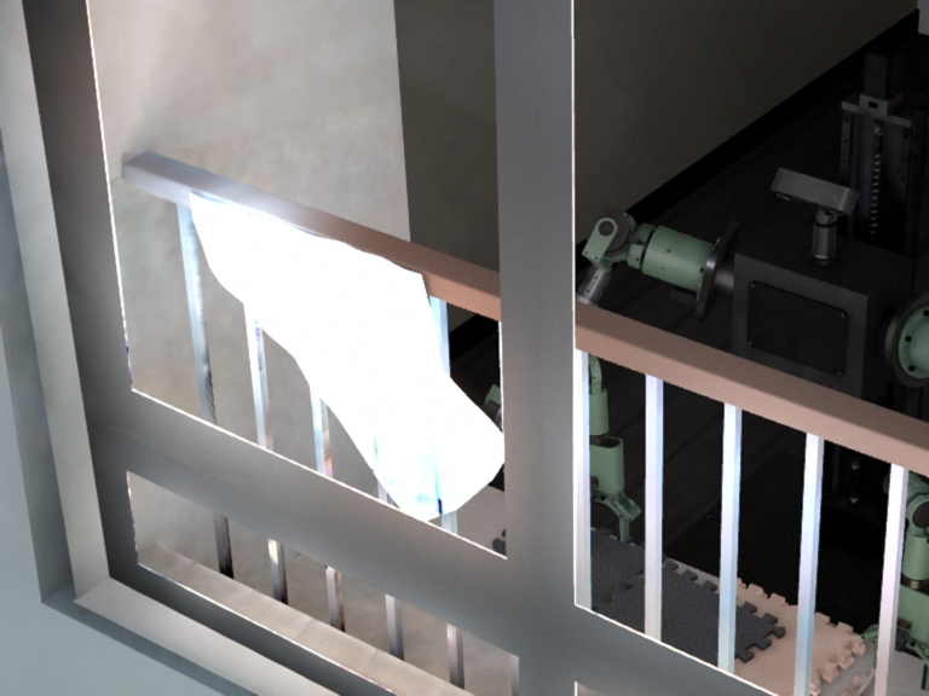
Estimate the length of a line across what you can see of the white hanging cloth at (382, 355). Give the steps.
Physical size ≈ 50.0 cm
Edge pixels: (277, 223), (484, 485)
Size in pixels = √((484 - 277)² + (485 - 223)²) = 334 px
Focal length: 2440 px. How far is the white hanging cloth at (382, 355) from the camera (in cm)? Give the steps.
Depth = focal length × physical size / size in pixels = 2440 × 50.0 / 334 = 365.3 cm
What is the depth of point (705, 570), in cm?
473.2
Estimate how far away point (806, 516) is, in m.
3.295
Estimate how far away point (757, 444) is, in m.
5.766
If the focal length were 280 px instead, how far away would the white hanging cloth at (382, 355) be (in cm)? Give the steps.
Depth = focal length × physical size / size in pixels = 280 × 50.0 / 334 = 41.9 cm
